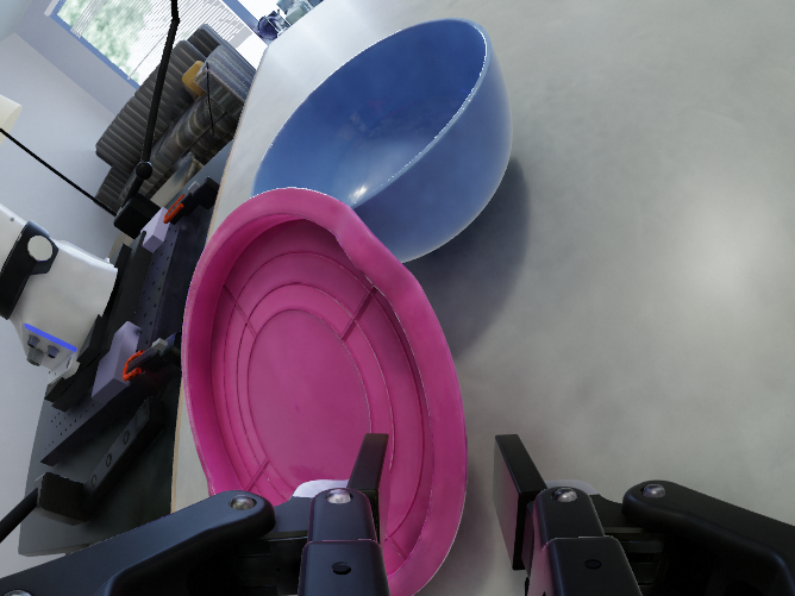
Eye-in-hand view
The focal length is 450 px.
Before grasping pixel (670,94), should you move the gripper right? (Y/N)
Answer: Y.
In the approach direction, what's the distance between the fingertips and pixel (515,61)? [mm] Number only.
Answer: 161
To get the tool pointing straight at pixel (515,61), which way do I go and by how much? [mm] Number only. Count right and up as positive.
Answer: 62, 214
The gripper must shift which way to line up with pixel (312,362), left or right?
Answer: left
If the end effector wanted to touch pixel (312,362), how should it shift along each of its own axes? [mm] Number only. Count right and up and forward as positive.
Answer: -48, 25, 48
